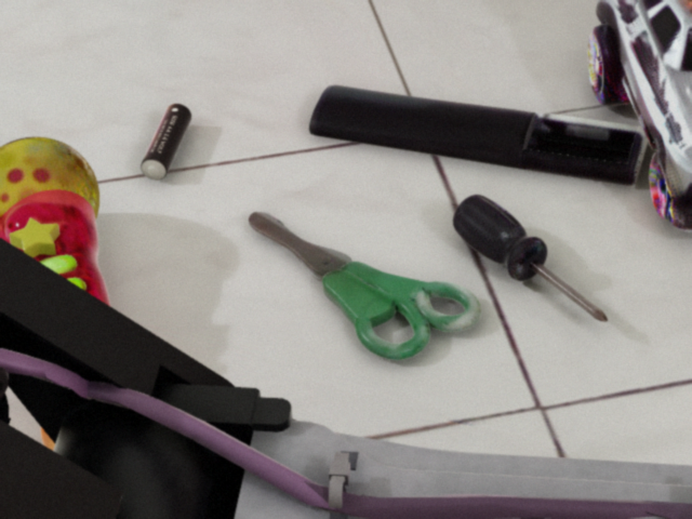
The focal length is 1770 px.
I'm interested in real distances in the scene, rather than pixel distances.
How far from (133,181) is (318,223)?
10.1cm

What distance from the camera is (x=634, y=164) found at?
880 mm

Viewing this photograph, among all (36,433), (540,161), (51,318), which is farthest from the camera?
(540,161)

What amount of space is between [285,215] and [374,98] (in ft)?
0.301

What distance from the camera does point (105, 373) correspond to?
518 millimetres

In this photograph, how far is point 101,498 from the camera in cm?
49.0

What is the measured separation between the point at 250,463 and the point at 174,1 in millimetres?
564

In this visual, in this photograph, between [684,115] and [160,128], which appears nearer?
[684,115]

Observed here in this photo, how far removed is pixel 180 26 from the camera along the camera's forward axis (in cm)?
100.4

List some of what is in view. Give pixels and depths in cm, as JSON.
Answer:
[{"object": "black remote control", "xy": [539, 152], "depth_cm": 89.1}, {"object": "green handled scissors", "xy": [377, 293], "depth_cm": 81.8}, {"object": "black stubby screwdriver", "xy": [475, 214], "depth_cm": 83.8}, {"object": "black battery", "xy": [168, 136], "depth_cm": 90.3}]

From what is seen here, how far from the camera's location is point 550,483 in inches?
19.83

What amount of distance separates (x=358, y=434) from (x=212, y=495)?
9.76 inches

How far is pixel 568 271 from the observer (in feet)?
2.749

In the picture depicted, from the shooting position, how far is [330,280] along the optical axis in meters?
0.826

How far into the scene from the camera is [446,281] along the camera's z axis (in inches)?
32.44

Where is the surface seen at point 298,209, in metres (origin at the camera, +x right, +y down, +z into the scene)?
(-0.023, -0.025, 0.879)

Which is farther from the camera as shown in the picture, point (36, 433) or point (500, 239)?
point (500, 239)

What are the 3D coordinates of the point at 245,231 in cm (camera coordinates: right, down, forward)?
(-4.9, -1.3, 86.7)
